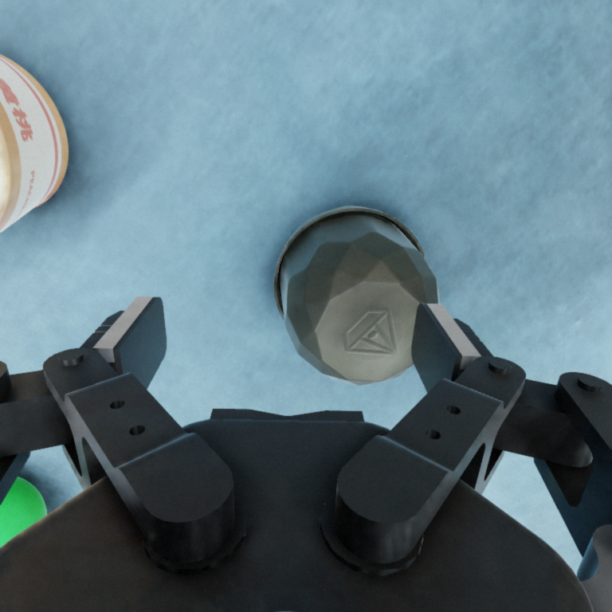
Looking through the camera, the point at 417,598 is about 5.5 centimeters away.
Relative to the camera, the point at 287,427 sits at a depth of 8.4 centimeters.
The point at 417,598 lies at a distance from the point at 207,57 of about 21.6 centimeters.
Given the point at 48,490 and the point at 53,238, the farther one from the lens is the point at 48,490.
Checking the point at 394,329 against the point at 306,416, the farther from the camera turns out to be the point at 394,329.
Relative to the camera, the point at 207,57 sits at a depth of 19.9 centimeters.
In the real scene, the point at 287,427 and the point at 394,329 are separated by 10.4 centimeters, point to point.
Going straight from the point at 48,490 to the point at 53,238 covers 18.1 centimeters.
